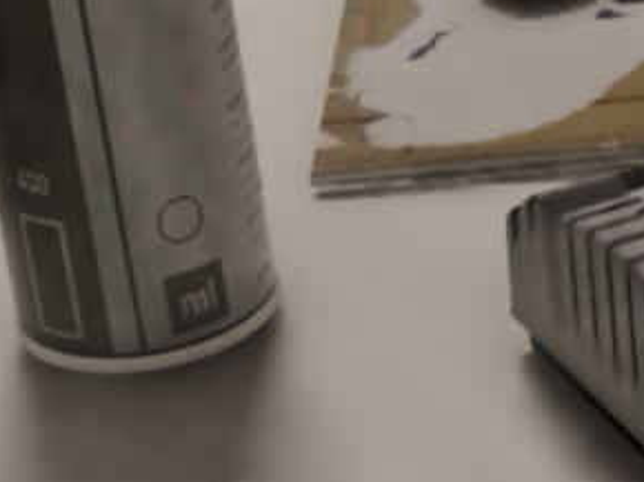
Q: Does the spray can near <134, 14> lie beyond 0.53 metres of the camera? Write 1 for yes and 0 for no.
A: 1
Q: the depth at point <49, 363> (m)? Number only.
A: 1.098
Q: If I'm looking through this camera, how far away is point <96, 334> (m)? Number only.
A: 1.086
Q: If I'm looking through this camera, how far away is point <176, 338> (m)? Number only.
A: 1.086
Q: What is the direct line distance between point <85, 238> and the spray can near <134, 14> (m)? Number only.
A: 0.058
